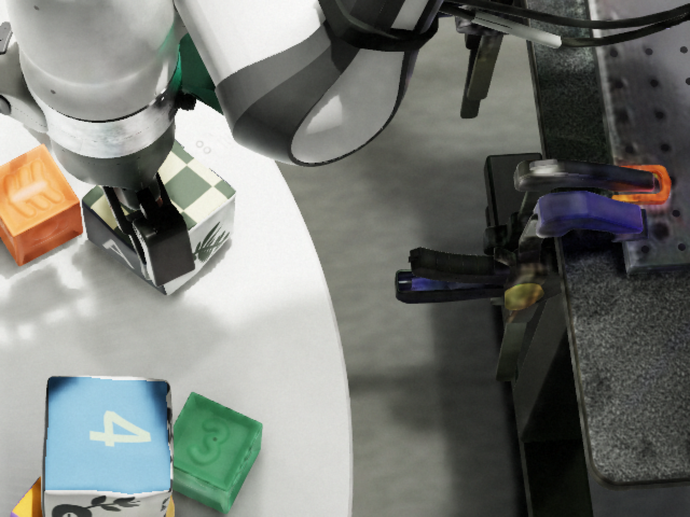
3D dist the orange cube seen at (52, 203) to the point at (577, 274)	1.2 ft
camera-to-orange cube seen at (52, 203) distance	5.0 ft
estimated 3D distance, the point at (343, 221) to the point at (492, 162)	0.6 ft
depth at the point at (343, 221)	7.9 ft
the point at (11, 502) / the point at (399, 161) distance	3.4 ft
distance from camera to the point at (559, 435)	7.1 ft
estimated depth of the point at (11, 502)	4.8 ft
